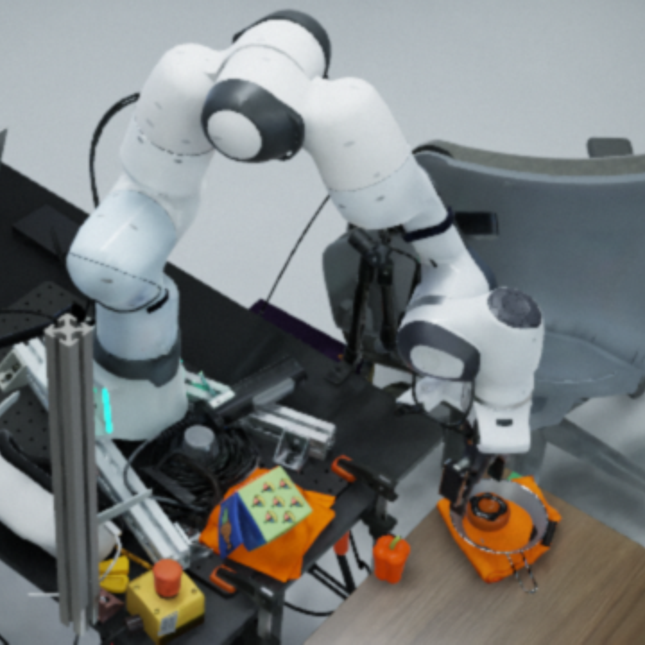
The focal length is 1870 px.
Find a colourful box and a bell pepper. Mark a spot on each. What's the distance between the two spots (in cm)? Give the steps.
Colourful box: at (260, 522), depth ~ 245.8 cm
Bell pepper: at (393, 554), depth ~ 249.4 cm
Offset across the image ~ 18.2 cm
Depth offset = 249.4 - 245.8 = 3.6 cm
Total distance = sqrt(offset across the image**2 + depth offset**2) = sqrt(18.2**2 + 3.6**2) = 18.6 cm
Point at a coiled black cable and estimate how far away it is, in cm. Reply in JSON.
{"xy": [160, 482], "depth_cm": 254.6}
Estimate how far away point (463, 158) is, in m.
2.61
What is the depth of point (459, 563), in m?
2.56
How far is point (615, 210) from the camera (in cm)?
276.5
